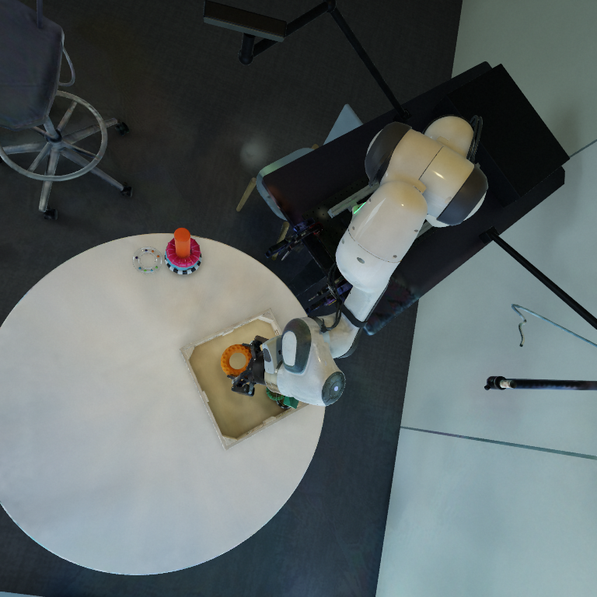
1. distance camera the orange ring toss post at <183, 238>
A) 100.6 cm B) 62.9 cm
A
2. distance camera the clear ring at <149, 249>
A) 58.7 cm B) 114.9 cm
B
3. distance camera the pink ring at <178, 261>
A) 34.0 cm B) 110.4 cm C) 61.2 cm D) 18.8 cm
B
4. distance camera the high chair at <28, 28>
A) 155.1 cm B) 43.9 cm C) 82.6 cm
A
